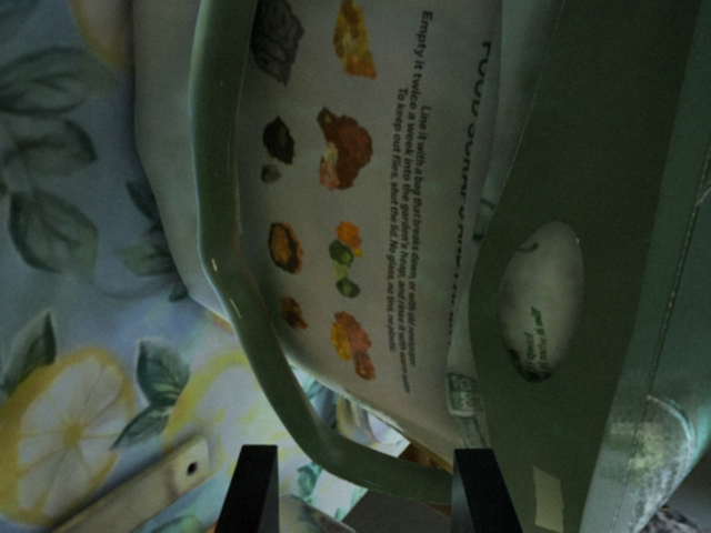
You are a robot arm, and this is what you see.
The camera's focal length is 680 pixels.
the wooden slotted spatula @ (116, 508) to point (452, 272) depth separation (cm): 13
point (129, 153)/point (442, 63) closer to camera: point (442, 63)
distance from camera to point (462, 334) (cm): 18
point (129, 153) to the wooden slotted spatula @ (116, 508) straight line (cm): 17
